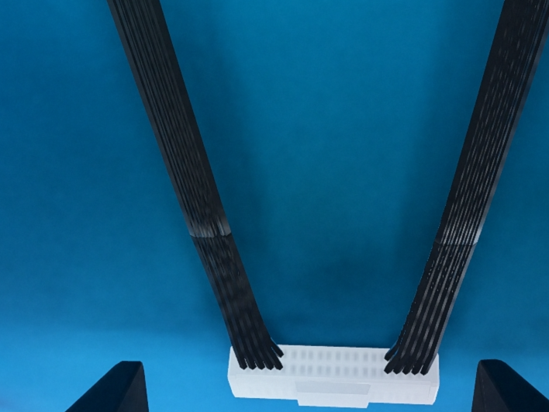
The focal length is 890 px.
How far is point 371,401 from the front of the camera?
0.129 m

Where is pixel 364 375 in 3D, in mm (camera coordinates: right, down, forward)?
(12, 24, 123)

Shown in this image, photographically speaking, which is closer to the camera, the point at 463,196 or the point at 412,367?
the point at 463,196

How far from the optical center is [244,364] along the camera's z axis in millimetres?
123

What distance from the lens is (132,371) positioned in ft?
0.349

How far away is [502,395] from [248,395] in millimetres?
44

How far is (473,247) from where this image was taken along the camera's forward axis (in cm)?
9.3

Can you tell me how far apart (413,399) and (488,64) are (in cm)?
7.0

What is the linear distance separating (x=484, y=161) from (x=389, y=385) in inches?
2.06

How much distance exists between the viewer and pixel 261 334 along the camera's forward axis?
0.115 m

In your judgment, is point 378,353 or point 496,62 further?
point 378,353

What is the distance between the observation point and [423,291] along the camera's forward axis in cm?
10.3

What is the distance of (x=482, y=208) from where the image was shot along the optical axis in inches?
3.39

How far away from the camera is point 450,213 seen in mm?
87

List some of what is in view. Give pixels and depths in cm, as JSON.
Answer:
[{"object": "black cable harness", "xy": [256, 343], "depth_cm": 11.8}]

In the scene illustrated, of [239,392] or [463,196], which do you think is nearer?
[463,196]

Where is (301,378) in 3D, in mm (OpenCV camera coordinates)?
(4, 24, 123)
